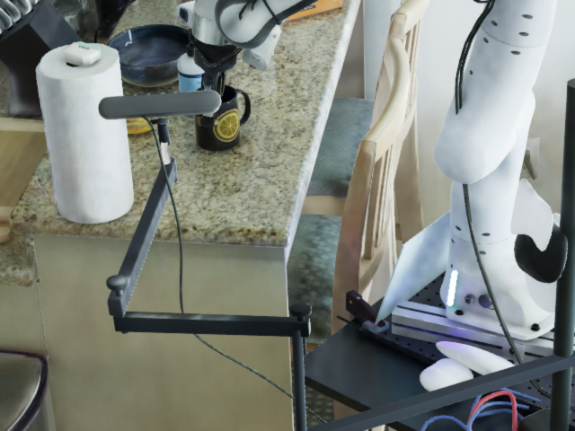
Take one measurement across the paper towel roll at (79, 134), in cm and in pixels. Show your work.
Actual size ≈ 14.5 cm
Edges: (45, 138), (126, 129)
Size in pixels = √((126 − 45)² + (138 − 129)²) = 81 px
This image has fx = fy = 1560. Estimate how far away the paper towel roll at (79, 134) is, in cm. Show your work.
Distance = focal length × actual size / size in pixels = 1560 × 14.5 / 81 = 279.3 cm
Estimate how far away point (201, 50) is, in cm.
267.4
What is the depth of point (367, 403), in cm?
260.6
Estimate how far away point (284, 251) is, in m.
2.71
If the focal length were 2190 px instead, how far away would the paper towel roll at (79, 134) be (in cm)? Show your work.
Distance = focal length × actual size / size in pixels = 2190 × 14.5 / 81 = 392.0 cm
